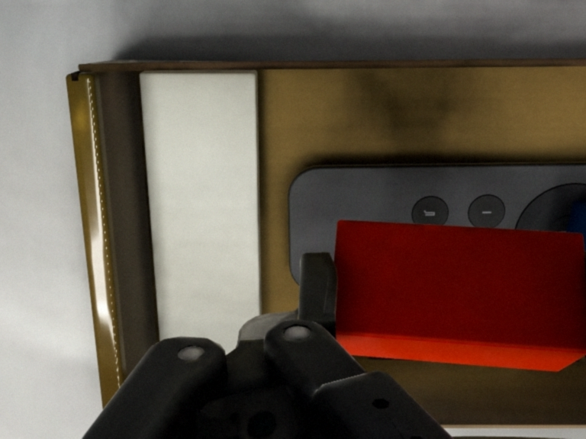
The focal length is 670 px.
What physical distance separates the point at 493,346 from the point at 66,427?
19.9cm

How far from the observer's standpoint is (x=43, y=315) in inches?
10.28

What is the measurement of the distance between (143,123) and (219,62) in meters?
0.050

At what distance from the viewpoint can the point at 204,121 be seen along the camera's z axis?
0.727ft

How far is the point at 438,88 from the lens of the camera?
0.744ft

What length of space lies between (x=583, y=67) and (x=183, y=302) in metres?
0.162

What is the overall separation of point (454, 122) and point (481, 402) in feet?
0.324

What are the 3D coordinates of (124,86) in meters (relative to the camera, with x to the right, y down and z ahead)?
(-0.054, -0.043, 0.214)

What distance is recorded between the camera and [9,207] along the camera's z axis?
0.246 metres

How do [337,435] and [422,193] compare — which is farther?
[422,193]

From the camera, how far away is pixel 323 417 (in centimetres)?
9.6

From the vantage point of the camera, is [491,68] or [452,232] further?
[491,68]

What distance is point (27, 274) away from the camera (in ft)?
0.838

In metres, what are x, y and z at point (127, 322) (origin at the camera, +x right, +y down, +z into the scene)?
(-0.055, 0.034, 0.221)

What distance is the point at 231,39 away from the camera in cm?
22.5

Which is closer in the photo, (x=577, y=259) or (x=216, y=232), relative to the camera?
(x=577, y=259)

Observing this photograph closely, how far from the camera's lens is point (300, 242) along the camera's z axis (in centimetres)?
23.8
